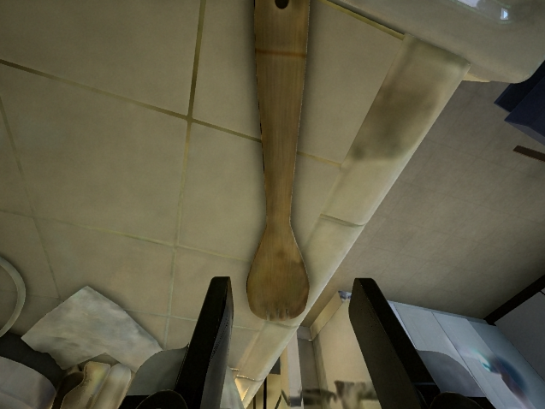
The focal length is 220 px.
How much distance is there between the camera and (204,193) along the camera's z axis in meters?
0.171

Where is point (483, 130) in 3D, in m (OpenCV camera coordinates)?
(0.993, -0.348, 1.054)

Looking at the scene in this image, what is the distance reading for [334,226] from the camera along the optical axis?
189mm

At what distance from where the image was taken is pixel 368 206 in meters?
0.177

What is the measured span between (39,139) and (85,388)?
319mm

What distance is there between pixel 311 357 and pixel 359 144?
6.508 feet

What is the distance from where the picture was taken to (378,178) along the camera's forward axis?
0.164m

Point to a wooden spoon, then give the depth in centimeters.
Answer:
(279, 58), 12.0 centimeters

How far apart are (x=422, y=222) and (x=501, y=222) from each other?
48.1 centimetres

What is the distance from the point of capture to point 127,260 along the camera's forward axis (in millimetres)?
208

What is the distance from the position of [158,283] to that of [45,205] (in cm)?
11.3

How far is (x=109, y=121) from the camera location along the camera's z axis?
14.2 cm

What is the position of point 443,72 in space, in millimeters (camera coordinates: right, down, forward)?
(98, -76, 129)

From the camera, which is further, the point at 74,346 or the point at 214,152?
the point at 74,346

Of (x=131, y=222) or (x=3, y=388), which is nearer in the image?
(x=131, y=222)

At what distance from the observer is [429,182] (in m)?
1.196

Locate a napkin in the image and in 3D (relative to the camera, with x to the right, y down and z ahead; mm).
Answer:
(84, 313), at (-196, 113, 232)

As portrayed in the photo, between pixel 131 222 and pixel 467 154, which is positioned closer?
pixel 131 222

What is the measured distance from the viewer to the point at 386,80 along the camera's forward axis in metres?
0.132
